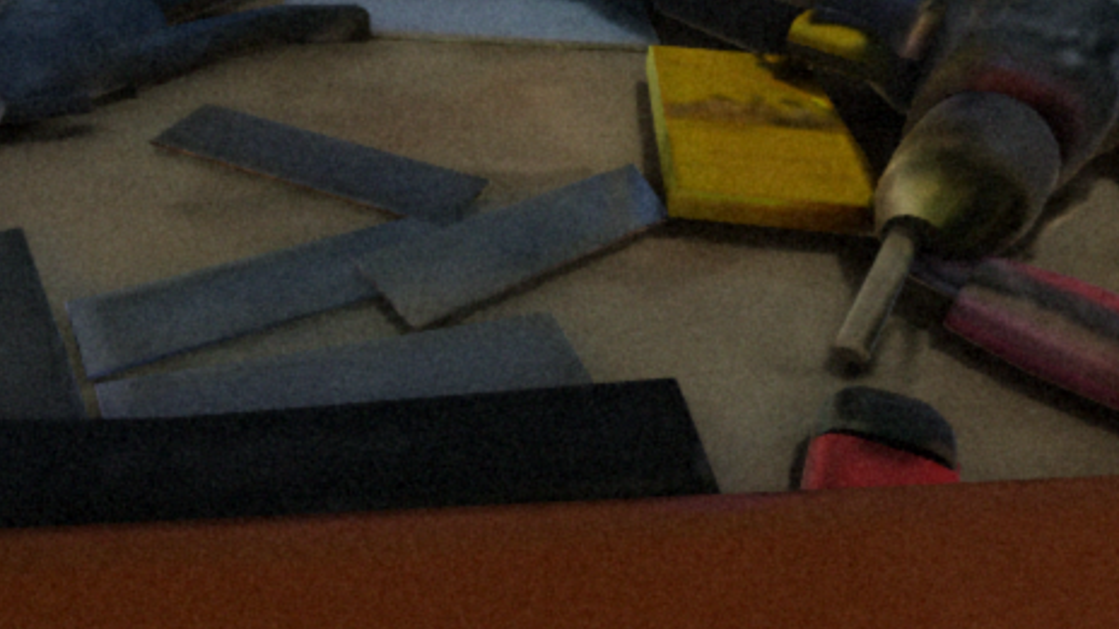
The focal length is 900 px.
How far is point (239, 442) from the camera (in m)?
0.17
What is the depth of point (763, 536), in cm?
15.4
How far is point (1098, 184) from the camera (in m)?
0.29
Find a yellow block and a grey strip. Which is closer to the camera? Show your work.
Yellow block: pixel (746, 128), depth ≈ 27.8 cm
Grey strip: pixel (213, 292), depth ≈ 22.4 cm
Comparison: 22.4 < 27.8
Answer: grey strip
